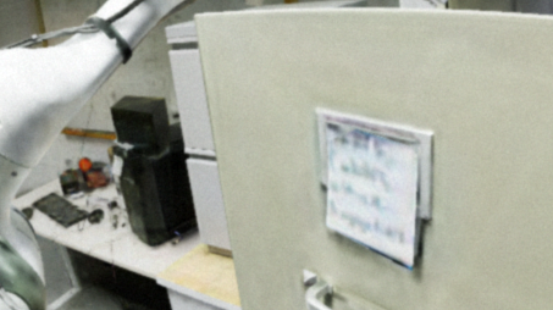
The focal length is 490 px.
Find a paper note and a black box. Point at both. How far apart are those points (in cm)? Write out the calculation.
Paper note: pixel (369, 215), depth ≈ 30.4 cm
Black box: pixel (136, 128), depth ≈ 176.8 cm
Difference in the image plane ≈ 48.0 cm
Depth difference = 176.8 - 30.4 = 146.4 cm
Distance = √(difference in the image plane² + depth difference²) = √(48.0² + 146.4²) = 154.1 cm
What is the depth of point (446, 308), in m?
0.280
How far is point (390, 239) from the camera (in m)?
0.294
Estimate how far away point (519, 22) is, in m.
0.194
